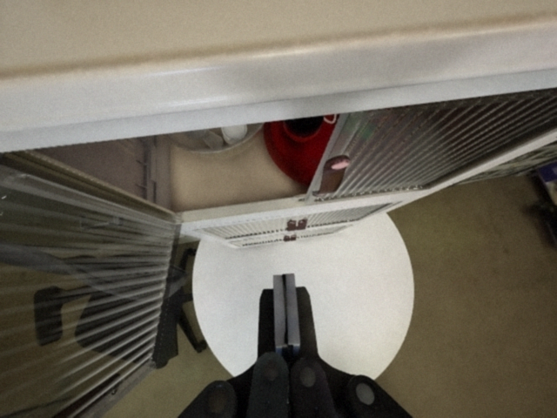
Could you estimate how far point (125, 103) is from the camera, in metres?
0.080 m
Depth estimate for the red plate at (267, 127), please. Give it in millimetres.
366 mm
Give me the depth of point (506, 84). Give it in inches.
4.1 in
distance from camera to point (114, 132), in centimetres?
9.9 cm
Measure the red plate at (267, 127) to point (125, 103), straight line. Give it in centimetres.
30.7 cm
